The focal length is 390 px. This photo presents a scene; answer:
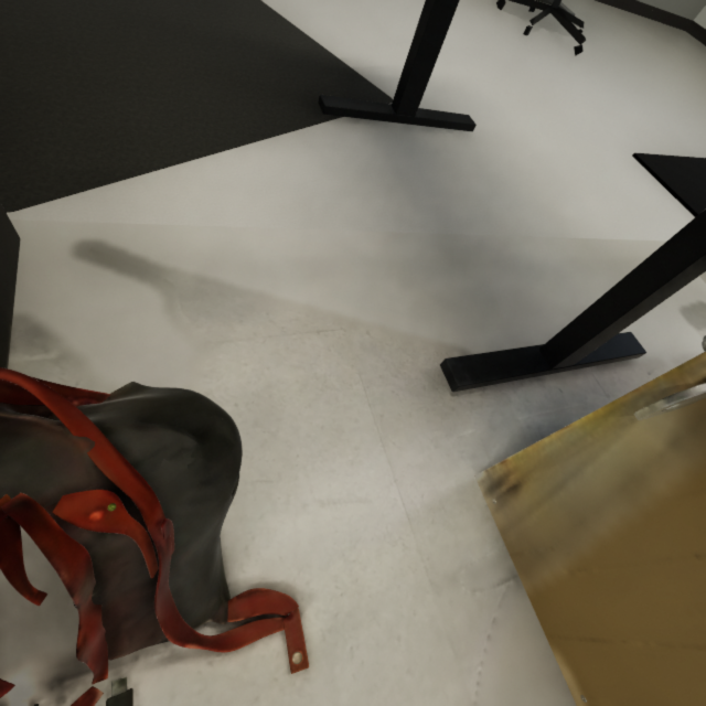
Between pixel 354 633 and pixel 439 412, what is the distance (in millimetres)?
406

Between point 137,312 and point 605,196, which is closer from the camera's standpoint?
point 137,312

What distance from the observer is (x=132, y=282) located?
0.762 metres

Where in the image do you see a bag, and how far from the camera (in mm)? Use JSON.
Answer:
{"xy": [94, 496], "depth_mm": 275}

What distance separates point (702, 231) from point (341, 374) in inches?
24.91

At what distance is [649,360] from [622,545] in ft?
2.551

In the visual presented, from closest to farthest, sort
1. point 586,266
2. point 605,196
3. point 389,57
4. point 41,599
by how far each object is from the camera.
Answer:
point 41,599, point 586,266, point 605,196, point 389,57

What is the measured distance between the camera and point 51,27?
1.130 metres

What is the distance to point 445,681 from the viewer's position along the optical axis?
0.559 m

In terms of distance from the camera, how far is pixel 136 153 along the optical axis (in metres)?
0.950

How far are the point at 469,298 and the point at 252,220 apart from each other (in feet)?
1.873

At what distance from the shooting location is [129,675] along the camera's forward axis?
1.561 ft

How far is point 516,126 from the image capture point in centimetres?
165.8

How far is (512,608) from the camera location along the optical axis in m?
0.635

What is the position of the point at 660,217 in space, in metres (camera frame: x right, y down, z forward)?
(1.223, -0.538, 1.564)

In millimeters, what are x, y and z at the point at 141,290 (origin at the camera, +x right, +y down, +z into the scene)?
(-408, -120, 759)

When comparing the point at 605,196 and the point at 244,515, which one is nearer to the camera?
the point at 244,515

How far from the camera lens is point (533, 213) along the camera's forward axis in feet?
4.312
